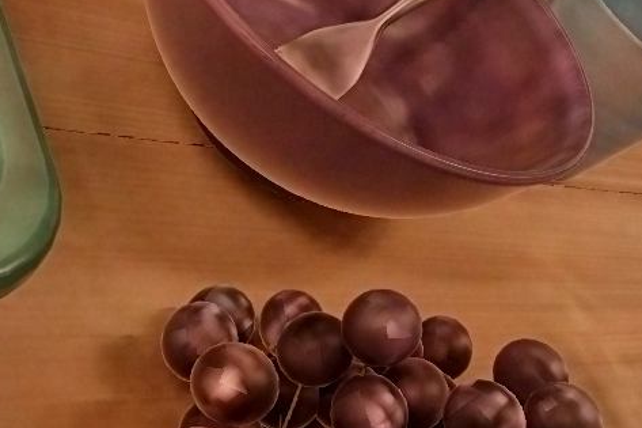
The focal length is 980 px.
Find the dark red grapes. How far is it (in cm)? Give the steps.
Position in the image: (223, 371)
Edge pixels: (192, 395), (588, 395)
Apparent size = 588 - 192 = 396 px
Real size ≈ 9.4 cm
Depth = focal length × real size / apparent size = 980 × 9.4 / 396 = 23.3 cm
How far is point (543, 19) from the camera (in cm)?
34.5
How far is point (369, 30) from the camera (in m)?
0.33
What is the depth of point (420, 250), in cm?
33.5
